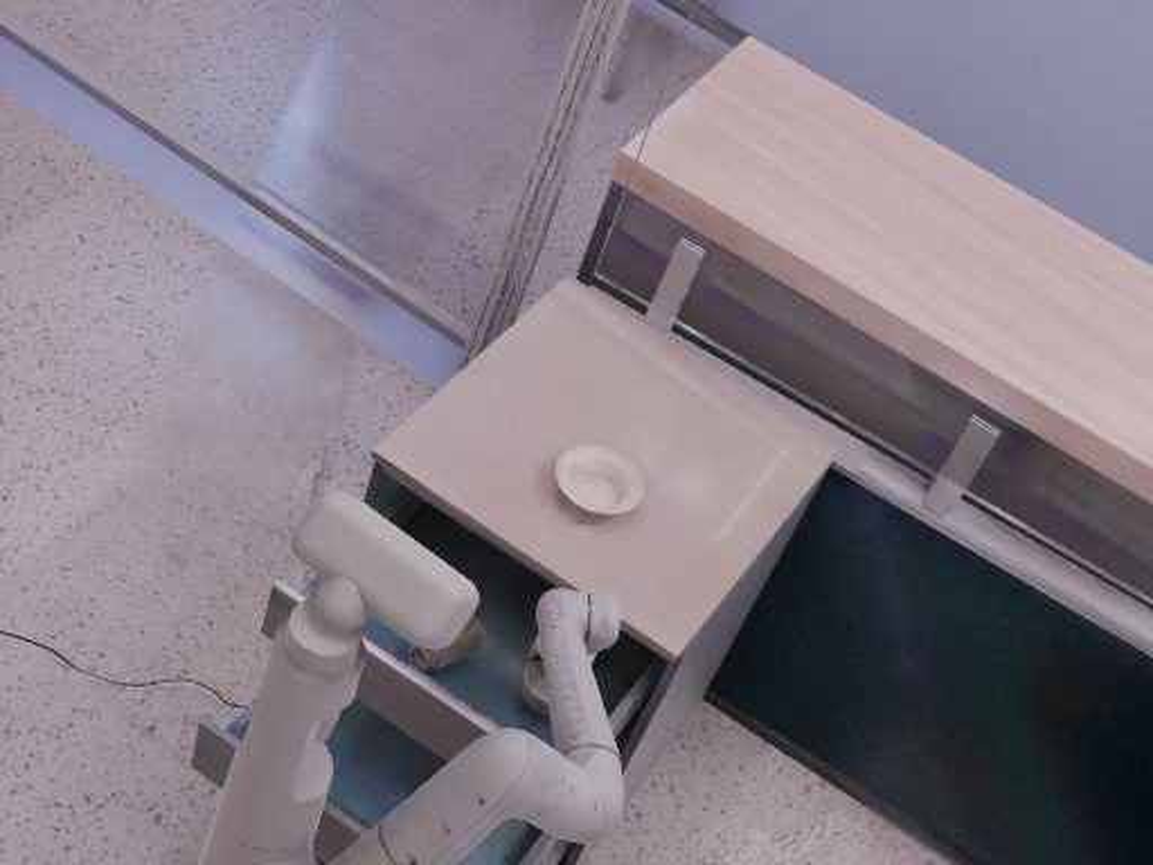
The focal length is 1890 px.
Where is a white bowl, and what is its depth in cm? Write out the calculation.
Pixel: (584, 465)
Endpoints: (556, 478), (641, 478)
Apparent span = 641 - 556 = 85 px
Physical span: about 15.1 cm
Depth = focal length * physical span / apparent span = 1890 * 15.1 / 85 = 335.8 cm
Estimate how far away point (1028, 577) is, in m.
3.458
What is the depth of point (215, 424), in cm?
423.7
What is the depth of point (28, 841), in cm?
343.4
